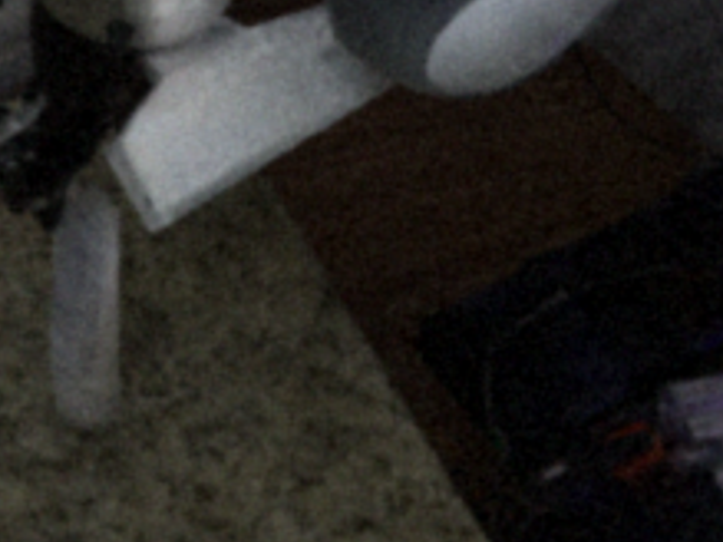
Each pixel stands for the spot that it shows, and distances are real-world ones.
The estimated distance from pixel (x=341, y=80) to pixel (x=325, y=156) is 1.62 m.
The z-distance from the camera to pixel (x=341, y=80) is 0.64 m.
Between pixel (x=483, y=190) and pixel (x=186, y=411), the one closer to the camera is pixel (x=186, y=411).
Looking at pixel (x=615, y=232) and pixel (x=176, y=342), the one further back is pixel (x=615, y=232).
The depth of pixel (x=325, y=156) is 2.25 m.
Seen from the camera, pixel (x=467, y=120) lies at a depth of 2.33 m.
